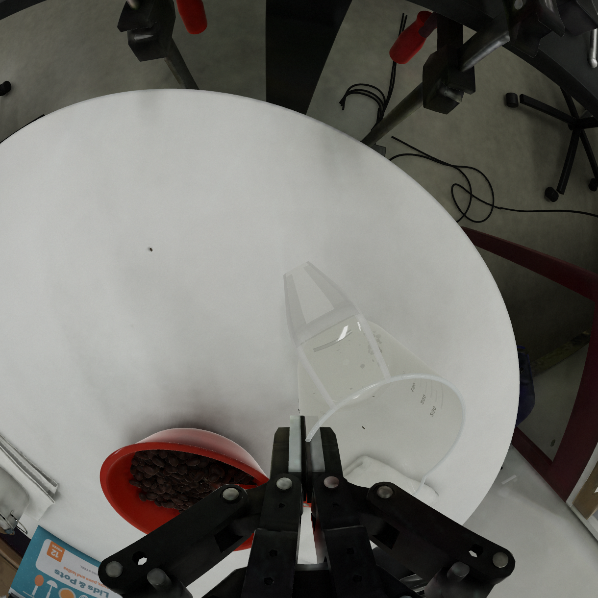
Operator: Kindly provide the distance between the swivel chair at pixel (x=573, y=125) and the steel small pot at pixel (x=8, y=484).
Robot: about 198.3 cm
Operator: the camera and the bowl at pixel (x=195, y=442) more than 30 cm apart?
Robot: no
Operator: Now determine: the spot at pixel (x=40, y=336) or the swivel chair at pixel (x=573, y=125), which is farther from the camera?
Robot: the swivel chair at pixel (x=573, y=125)
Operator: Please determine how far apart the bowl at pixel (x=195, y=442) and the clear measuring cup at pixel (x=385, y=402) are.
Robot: about 13.7 cm
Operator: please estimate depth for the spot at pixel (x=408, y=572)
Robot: about 27.1 cm
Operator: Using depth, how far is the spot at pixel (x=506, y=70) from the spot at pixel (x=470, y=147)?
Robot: about 49.0 cm
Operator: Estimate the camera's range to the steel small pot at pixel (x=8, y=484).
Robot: about 21.4 cm
